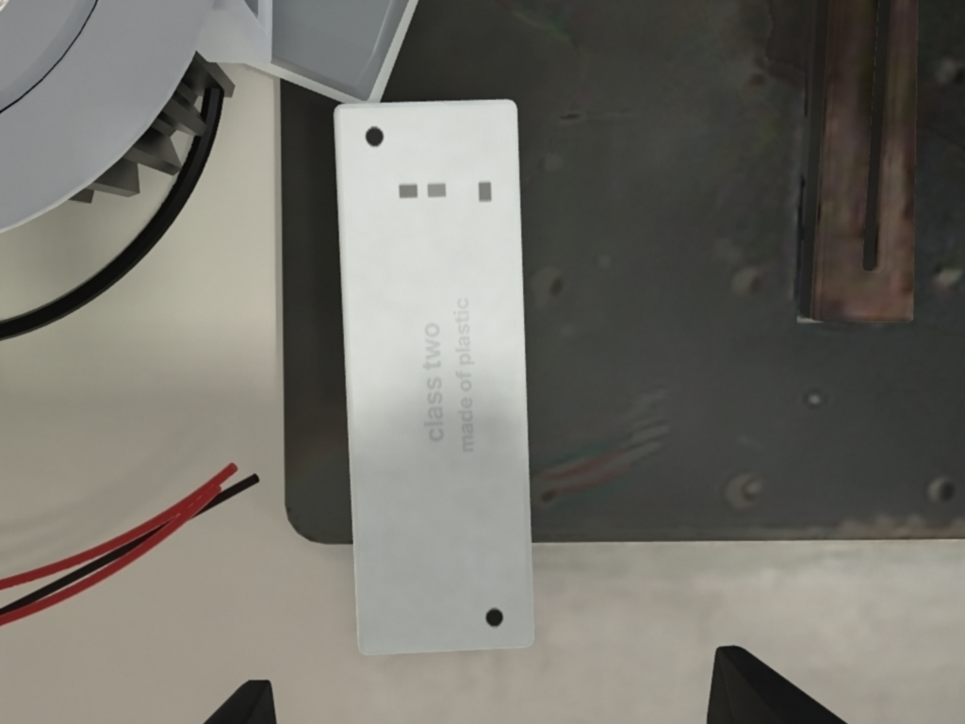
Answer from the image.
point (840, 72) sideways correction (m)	0.067 to the right
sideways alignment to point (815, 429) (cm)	6.6 to the right
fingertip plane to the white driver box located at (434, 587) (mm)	35
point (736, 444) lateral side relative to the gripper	right
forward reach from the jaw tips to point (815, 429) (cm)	6.4
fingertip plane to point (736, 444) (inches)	2.5
